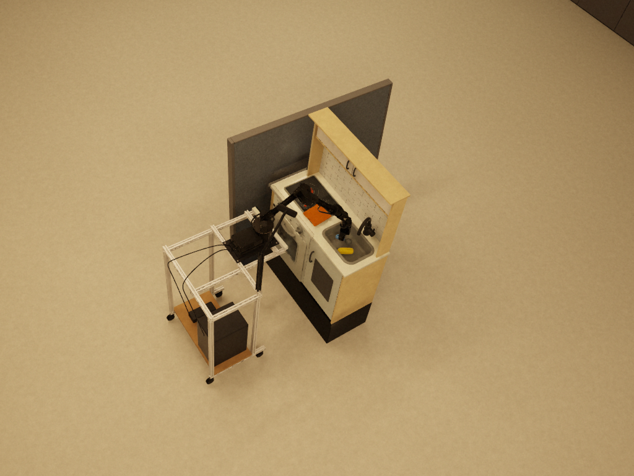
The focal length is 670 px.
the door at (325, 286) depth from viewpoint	3.33 m
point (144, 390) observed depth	3.36 m
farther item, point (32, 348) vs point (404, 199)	point (32, 348)
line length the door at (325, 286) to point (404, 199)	0.68 m
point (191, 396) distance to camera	3.37 m
